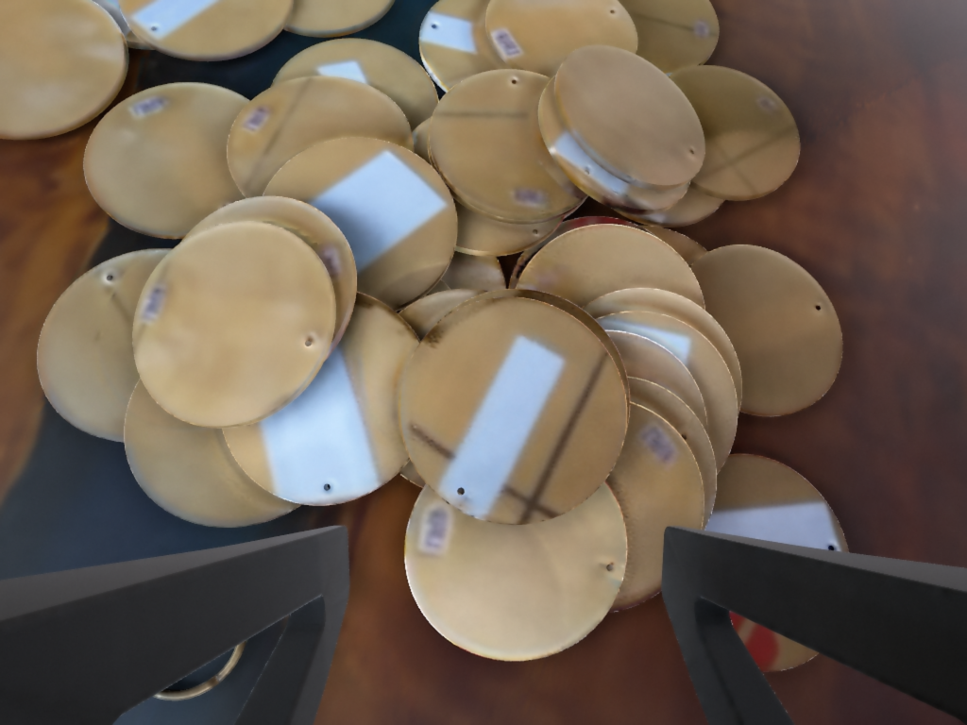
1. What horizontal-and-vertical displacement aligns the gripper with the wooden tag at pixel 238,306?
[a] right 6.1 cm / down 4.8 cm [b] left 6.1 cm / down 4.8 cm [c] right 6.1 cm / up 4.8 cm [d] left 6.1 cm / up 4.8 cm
d
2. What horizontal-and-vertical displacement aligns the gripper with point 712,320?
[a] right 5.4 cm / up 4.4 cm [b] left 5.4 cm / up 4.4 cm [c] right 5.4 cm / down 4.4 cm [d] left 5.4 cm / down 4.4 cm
a
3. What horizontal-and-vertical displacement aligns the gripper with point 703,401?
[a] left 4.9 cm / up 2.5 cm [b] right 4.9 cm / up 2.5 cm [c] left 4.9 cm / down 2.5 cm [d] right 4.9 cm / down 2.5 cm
b
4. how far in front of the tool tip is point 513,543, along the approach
1.5 cm
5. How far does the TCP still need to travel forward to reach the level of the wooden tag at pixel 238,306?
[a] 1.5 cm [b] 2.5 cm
b
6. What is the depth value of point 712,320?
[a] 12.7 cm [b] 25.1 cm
a
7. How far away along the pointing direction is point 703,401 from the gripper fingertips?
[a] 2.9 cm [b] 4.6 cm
a
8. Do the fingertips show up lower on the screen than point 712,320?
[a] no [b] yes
b
